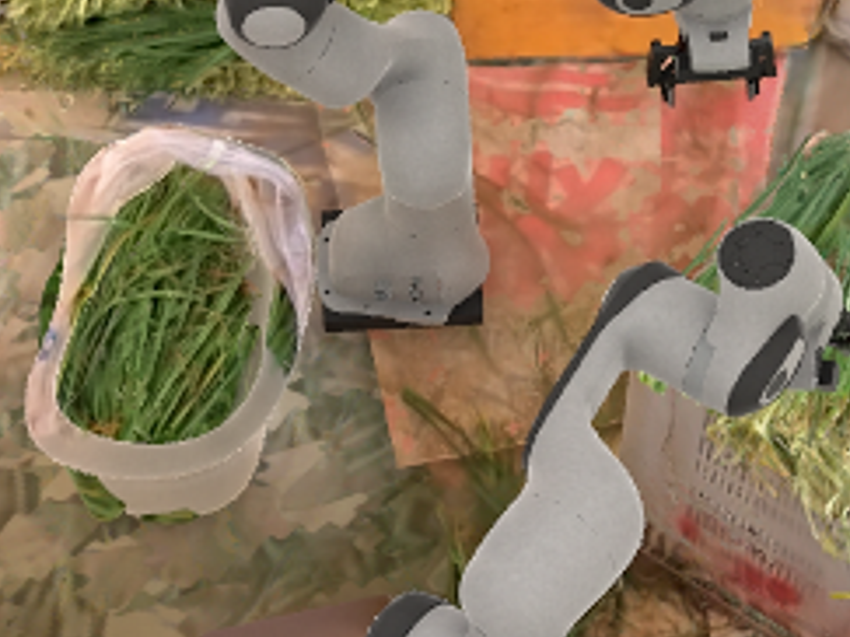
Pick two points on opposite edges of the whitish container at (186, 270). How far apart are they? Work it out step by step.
True size ≈ 45.9 cm
Edges: (129, 514), (218, 136)
Apparent size = √((218 - 129)² + (514 - 136)²) = 388 px
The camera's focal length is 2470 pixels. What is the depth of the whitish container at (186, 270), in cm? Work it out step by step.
Distance = focal length · true size / apparent size = 2470 · 45.9 / 388 = 292.2 cm
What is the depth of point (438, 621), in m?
2.135
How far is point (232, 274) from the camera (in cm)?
289.1
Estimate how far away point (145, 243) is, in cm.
292.5
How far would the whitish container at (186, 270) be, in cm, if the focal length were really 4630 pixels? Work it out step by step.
Distance = focal length · true size / apparent size = 4630 · 45.9 / 388 = 547.7 cm
